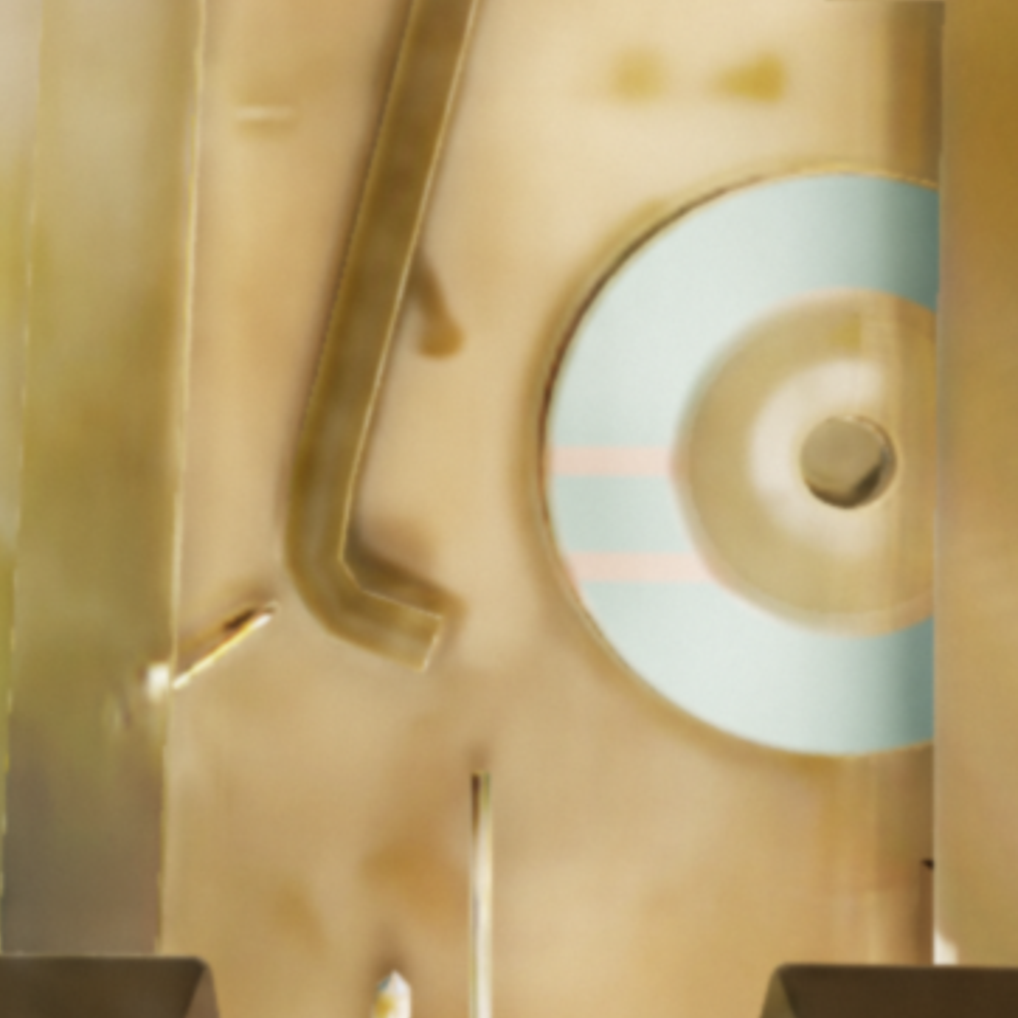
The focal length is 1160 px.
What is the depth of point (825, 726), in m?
0.195
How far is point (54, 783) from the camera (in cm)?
20.0
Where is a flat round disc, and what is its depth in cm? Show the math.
Position in the image: (850, 614)
Edge pixels: (736, 736), (743, 185)
Span in pixels = √((743 - 736)² + (736 - 185)²) = 551 px
Physical span ≈ 9.3 cm
Distance = focal length · physical span / span in pixels = 1160 · 9.3 / 551 = 19.6 cm
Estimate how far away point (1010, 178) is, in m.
0.161
